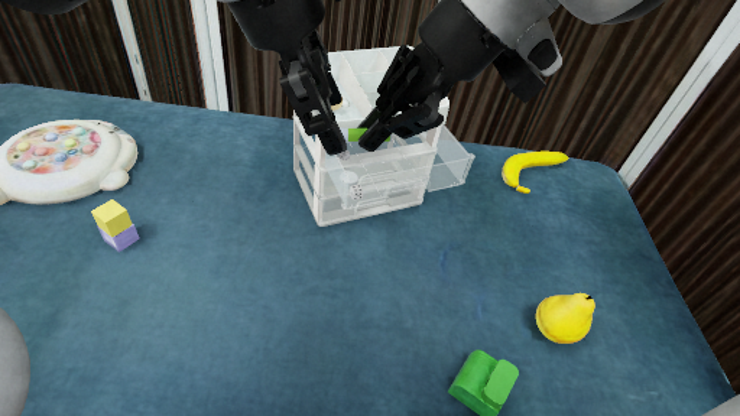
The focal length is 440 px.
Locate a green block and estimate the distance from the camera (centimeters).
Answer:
(486, 380), 57.1 centimeters

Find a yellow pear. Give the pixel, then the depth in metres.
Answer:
[561,318], 0.624 metres

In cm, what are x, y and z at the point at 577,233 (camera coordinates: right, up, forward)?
(39.4, -4.8, 83.5)

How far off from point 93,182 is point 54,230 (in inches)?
3.87

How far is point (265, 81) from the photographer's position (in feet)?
3.510

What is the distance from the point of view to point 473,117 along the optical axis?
1126mm

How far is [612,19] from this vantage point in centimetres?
29.3

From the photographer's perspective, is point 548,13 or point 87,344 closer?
point 548,13

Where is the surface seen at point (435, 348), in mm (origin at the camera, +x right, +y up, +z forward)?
(95, -203, 635)

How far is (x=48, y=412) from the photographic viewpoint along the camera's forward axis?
520 mm

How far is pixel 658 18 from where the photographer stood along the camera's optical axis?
31.84 inches

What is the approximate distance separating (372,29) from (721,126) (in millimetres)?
720

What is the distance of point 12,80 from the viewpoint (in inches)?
44.34

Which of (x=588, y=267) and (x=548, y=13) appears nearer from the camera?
(x=548, y=13)

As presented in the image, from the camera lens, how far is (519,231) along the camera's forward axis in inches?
32.28

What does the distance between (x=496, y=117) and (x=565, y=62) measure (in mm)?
204

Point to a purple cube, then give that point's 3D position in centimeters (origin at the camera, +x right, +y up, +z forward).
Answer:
[127,239], at (-37.9, -4.9, 68.9)

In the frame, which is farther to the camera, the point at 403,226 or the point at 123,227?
the point at 403,226

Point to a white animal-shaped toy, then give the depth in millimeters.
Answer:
(84, 159), 773 millimeters

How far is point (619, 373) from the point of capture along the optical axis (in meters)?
0.641

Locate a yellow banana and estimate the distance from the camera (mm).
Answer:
(547, 158), 950 mm

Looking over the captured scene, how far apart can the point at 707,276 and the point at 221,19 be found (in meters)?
1.199
